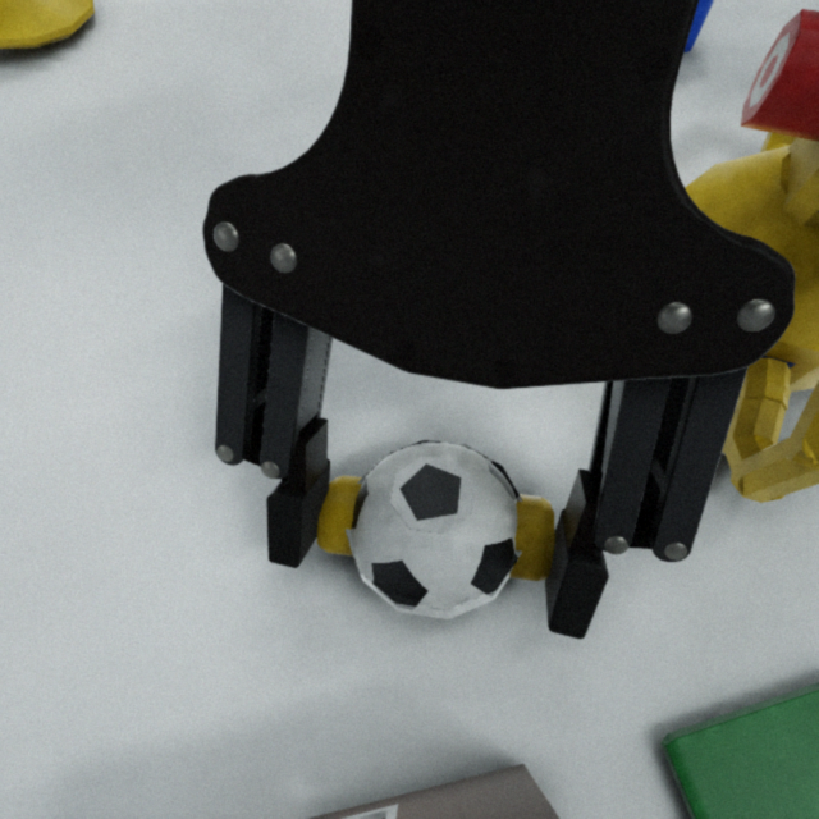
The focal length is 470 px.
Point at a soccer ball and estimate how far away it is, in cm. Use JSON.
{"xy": [430, 515], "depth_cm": 10.1}
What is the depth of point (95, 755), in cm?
11.4
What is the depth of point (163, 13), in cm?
24.4
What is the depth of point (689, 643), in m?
0.12
